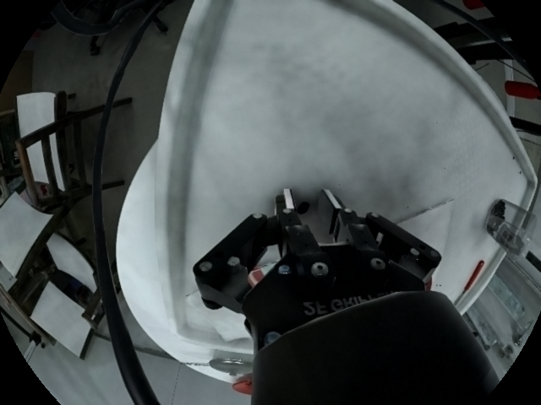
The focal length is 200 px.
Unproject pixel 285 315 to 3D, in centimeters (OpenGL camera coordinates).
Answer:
(0.5, -3.9, -6.3)

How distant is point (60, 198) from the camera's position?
43.3 centimetres

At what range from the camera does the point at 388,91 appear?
13.2 cm

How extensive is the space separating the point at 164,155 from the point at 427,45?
23.8 centimetres

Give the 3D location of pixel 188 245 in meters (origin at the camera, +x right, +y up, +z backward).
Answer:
(-0.083, -0.043, -0.190)

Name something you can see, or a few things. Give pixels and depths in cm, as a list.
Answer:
- red handled knife [466,288]: 26.7 cm
- clear plastic container [494,222]: 15.4 cm
- wooden armchair [47,170]: 35.1 cm

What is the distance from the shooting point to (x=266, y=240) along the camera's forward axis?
121 mm

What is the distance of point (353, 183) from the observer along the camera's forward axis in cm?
16.7

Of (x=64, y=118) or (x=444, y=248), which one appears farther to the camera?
(x=64, y=118)

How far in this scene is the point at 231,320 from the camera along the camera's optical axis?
221mm

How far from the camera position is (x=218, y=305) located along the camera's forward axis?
86 mm

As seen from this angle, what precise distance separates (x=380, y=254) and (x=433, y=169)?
0.524ft

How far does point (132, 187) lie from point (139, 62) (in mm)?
950

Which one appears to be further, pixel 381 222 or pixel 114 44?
pixel 114 44

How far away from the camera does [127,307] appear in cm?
95.5

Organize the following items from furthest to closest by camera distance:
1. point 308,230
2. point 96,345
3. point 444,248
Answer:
point 96,345 > point 444,248 > point 308,230

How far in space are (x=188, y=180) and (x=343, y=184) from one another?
0.438ft

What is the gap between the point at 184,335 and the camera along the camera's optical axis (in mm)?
237
